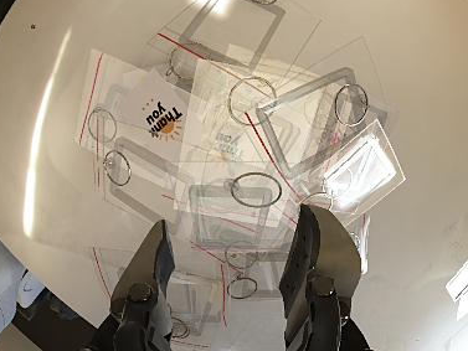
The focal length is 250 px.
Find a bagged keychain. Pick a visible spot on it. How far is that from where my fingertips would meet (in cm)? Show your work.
Where the fingertips would meet: pixel (229, 223), depth ≈ 13.0 cm
Bagged keychain: pixel (231, 205), depth ≈ 13.7 cm
Forward = object depth − fingertip depth = 13.7 − 13.0 = 0.7 cm
Right of the fingertips ≈ 0.1 cm
Down from the fingertips ≈ -1.0 cm
Straight-line distance = √(forward² + right² + down²) = √(0.7² + 0.1² + (-1.0)²) = 1.2 cm
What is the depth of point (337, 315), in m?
0.065
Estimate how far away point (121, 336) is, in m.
0.060
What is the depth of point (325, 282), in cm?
7.4
